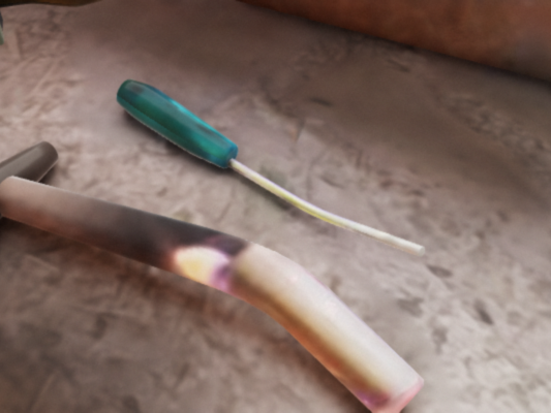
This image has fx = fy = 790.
which is deeper the spot at x=354, y=230 or the spot at x=337, y=358
Tell me briefly. I'd go with the spot at x=354, y=230.
Is the spot at x=258, y=179 at a shallower depth than the spot at x=432, y=23? Answer yes or no. Yes
Can you estimate how far the spot at x=432, y=23 is from the spot at x=354, y=230 (m)? Tell me briefly. About 0.204 metres apart.
What's the depth of the spot at x=118, y=245 in this frame (m)? Tell me briefly. Roughly 0.414 metres from the viewpoint.
I'm wondering how far the spot at x=124, y=97 is from the spot at x=118, y=245. Report lengths in m. Tell me briefly. It's about 0.131 metres.
The spot at x=124, y=97 — depth (m)? Tell me briefly. I'd estimate 0.507 metres.
What is the depth value of the spot at x=149, y=90 (m)? Tell me briefly. 0.504 metres.
